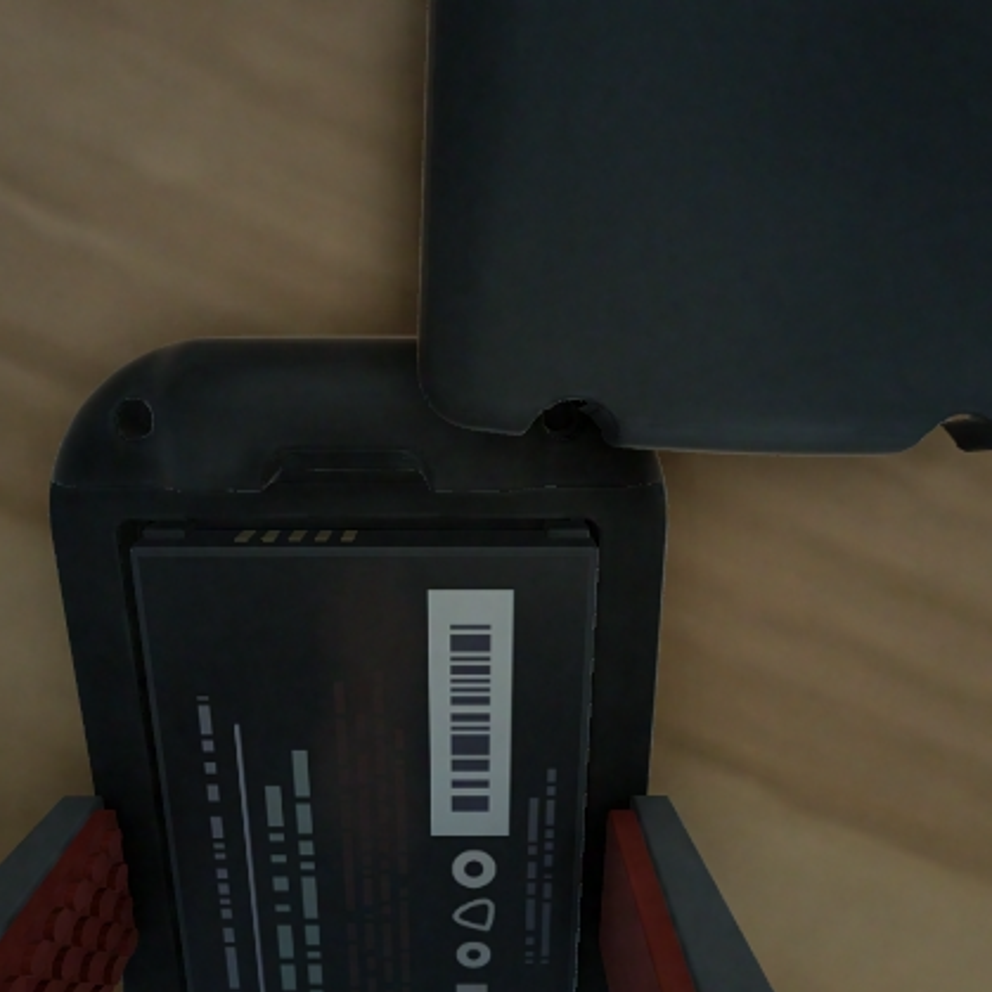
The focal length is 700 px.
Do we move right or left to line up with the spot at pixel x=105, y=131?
left

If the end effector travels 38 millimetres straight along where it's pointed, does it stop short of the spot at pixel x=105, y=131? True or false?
false

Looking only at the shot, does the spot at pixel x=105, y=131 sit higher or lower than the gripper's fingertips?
higher

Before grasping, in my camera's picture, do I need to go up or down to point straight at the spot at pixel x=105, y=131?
up

